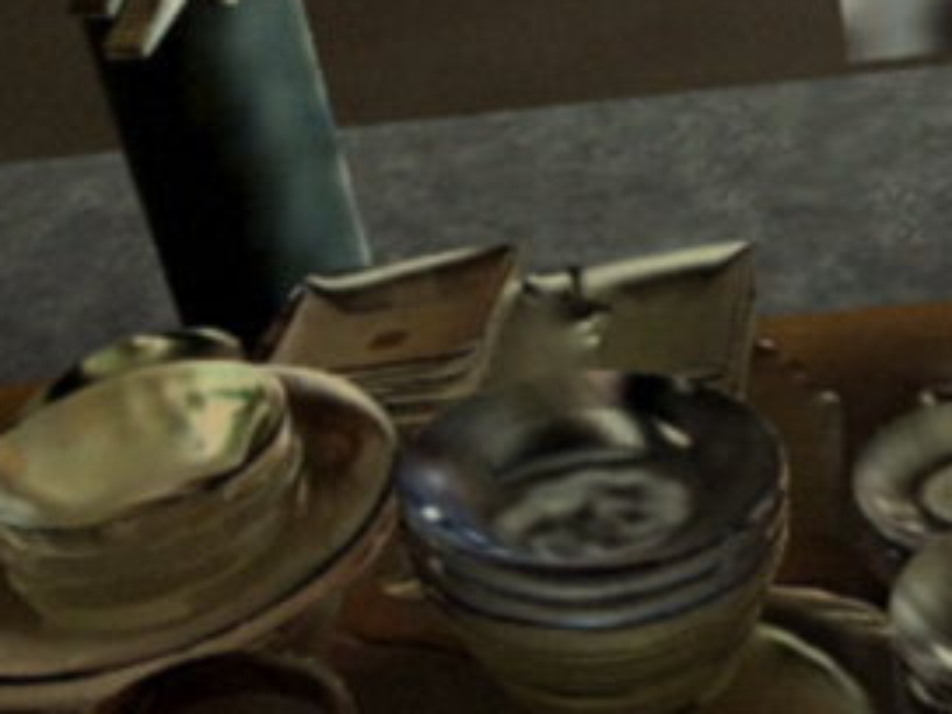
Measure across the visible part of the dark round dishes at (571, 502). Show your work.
Physical size ≈ 13.6 cm
Edge pixels: (396, 502), (787, 502)
Size in the image = 787 - 396 = 391 px
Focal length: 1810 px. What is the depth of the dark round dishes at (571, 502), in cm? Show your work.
Depth = focal length · physical size / size in the image = 1810 · 13.6 / 391 = 63.0 cm
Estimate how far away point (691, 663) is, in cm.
62.8
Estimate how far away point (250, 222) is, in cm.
132.1
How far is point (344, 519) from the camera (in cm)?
65.8
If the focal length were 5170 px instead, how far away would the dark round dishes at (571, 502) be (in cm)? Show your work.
Depth = focal length · physical size / size in the image = 5170 · 13.6 / 391 = 179.8 cm
